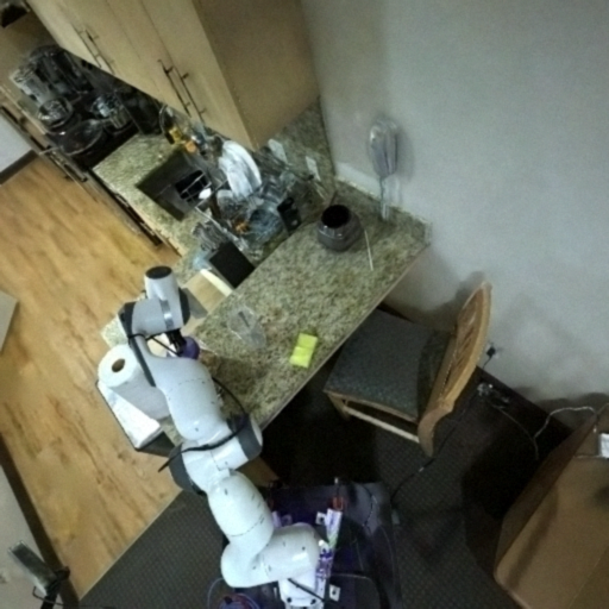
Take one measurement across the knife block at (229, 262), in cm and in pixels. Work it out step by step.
Actual size ≈ 14.2 cm
Edges: (217, 274), (242, 252)
Size in the image = √((242 − 217)² + (274 − 252)²) = 33 px
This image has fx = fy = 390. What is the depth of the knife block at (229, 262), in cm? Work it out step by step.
Distance from the camera = focal length × actual size / size in the image = 390 × 14.2 / 33 = 167.8 cm
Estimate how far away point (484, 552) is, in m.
1.787
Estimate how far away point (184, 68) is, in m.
1.198
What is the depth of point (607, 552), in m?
1.340
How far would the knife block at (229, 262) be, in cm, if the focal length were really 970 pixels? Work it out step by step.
Distance from the camera = focal length × actual size / size in the image = 970 × 14.2 / 33 = 417.4 cm
